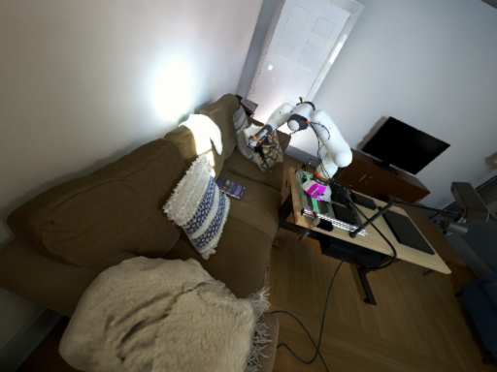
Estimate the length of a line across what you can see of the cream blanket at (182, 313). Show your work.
Actual span ~ 54.4 cm
Endpoints: (73, 313), (263, 313)
Span in the image = 263 - 73 = 190 px
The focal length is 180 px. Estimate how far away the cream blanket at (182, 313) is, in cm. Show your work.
Depth = focal length * actual span / span in the image = 180 * 54.4 / 190 = 51.5 cm
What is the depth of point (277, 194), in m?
1.631
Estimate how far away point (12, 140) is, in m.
0.502
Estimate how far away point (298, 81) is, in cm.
280.0
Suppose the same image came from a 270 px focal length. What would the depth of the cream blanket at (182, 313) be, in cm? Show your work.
Depth = focal length * actual span / span in the image = 270 * 54.4 / 190 = 77.3 cm
